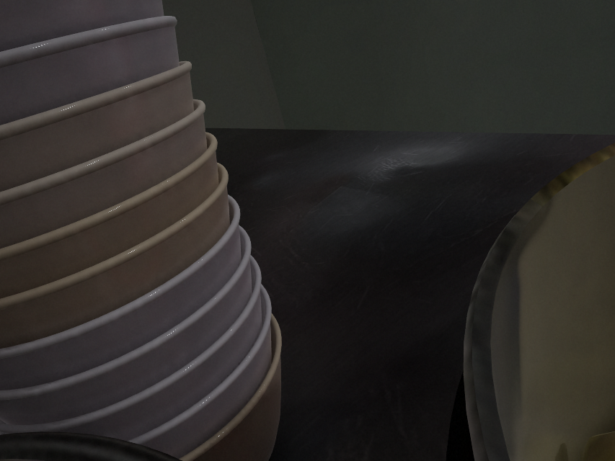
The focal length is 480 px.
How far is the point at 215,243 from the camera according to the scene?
0.426ft

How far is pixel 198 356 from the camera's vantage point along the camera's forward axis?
0.400ft

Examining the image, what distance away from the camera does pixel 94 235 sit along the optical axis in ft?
0.33

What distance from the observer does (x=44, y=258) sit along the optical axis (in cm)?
9.8

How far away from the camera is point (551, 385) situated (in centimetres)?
7.0

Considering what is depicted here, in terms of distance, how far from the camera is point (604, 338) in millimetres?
80

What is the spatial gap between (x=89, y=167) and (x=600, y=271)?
3.66 inches

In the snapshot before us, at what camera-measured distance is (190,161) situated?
0.397ft

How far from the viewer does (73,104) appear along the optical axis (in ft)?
0.30

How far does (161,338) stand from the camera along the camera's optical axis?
11.3 cm

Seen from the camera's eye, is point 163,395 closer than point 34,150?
No

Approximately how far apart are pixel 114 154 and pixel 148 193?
1.1 cm

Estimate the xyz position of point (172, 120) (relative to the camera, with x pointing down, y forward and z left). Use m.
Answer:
(-0.026, 0.116, 0.033)

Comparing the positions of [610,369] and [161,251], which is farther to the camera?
[161,251]

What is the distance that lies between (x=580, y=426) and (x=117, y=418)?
97 mm

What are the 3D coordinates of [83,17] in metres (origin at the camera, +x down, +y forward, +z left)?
(-0.042, 0.094, 0.044)

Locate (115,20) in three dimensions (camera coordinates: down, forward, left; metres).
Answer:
(-0.044, 0.101, 0.040)

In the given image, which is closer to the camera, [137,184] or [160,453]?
[160,453]

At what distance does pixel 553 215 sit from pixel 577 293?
0.02 meters

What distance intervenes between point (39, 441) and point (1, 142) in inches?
2.22
